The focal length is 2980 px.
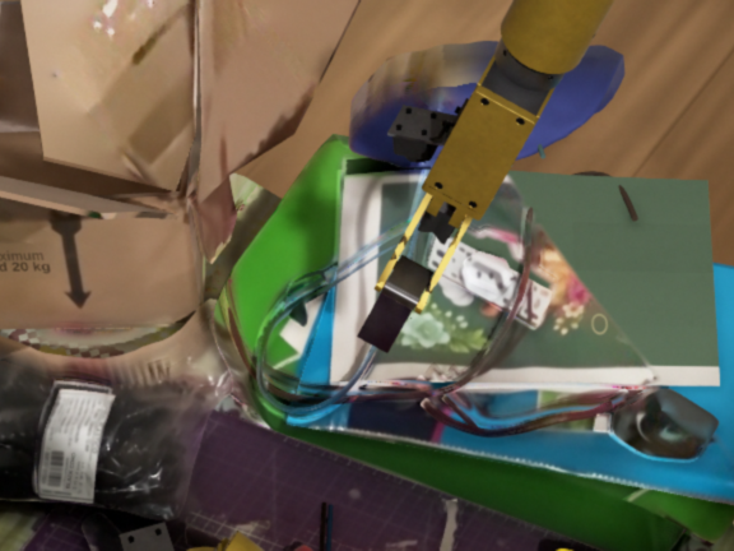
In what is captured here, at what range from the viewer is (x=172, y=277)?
2.080 meters

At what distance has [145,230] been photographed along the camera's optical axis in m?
2.045

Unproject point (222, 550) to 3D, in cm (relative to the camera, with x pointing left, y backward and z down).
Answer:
(7.0, -143.8, 13.3)

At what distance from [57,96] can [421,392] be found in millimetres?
329

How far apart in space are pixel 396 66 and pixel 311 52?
0.498 feet

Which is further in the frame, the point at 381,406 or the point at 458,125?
the point at 381,406

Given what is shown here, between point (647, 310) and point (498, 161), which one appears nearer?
point (498, 161)

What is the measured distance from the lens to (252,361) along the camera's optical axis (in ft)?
6.604

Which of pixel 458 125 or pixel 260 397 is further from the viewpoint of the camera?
pixel 260 397

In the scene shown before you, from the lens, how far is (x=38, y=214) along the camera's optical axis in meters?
2.034

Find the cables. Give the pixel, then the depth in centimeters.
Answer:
[269,332], 201.7 centimeters

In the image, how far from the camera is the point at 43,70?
2.055 metres

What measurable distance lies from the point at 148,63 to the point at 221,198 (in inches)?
4.27

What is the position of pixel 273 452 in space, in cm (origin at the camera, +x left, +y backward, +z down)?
(6.4, -202.3, 12.0)

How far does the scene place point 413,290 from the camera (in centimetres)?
176.6

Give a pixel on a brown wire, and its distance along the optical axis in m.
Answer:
(600, 410), 1.953 m

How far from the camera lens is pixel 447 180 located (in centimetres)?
174.1

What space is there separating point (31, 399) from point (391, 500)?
9.81 inches

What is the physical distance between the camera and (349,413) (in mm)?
1969
